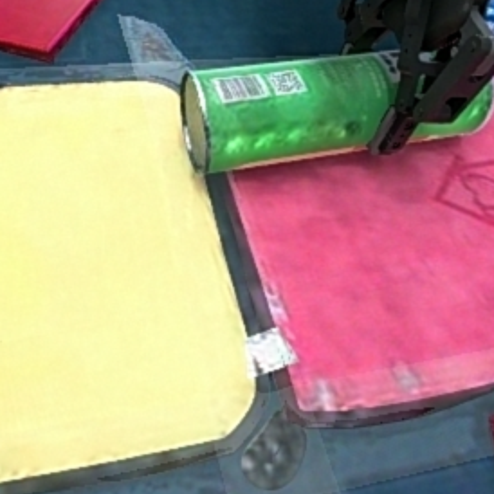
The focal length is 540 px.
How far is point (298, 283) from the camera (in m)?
0.329
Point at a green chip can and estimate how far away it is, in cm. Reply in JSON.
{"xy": [280, 94], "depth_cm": 33.4}
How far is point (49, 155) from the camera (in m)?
0.370
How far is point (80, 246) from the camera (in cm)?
32.9
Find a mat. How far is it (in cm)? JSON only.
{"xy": [11, 273], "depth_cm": 31.4}
